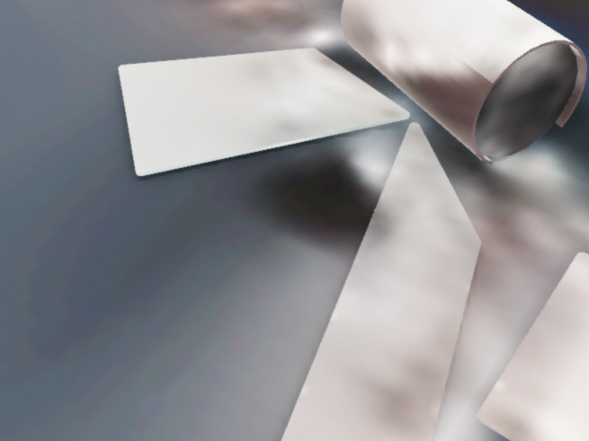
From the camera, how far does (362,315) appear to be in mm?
117

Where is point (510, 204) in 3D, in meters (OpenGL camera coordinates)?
(0.038, 0.003, -0.137)

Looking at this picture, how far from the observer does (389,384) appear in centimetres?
10.8

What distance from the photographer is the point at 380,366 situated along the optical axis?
110mm

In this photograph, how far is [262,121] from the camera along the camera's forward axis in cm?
15.2

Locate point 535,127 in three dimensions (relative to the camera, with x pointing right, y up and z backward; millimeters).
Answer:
(45, 17, -145)

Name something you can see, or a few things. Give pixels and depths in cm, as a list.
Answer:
- roll [498,99]: 13.4 cm
- flat angular strip [379,425]: 10.3 cm
- paper [188,97]: 15.8 cm

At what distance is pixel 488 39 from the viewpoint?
0.435ft

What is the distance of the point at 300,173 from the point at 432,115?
28mm

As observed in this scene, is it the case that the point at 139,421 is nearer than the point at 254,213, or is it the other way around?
the point at 139,421

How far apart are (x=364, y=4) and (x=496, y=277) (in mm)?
62

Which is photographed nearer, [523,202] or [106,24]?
[523,202]

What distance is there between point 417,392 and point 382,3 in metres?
0.078

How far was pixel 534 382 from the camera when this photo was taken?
0.361 ft

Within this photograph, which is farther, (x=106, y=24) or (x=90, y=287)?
(x=106, y=24)

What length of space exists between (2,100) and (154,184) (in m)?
0.044

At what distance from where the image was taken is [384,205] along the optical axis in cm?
13.5

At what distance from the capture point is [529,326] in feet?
0.386
